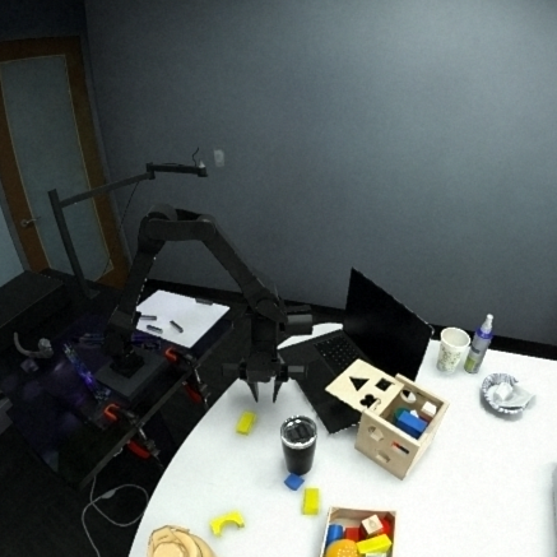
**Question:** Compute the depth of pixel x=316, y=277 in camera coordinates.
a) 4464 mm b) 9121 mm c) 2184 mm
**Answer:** c

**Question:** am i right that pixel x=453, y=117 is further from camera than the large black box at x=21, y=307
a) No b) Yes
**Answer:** b

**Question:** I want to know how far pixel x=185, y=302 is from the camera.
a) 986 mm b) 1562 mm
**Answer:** a

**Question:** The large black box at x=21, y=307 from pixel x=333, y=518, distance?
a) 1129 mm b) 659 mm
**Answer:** a

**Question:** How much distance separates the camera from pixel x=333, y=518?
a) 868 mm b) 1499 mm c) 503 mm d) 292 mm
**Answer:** c

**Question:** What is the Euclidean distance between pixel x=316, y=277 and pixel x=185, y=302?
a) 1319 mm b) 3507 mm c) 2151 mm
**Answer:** a

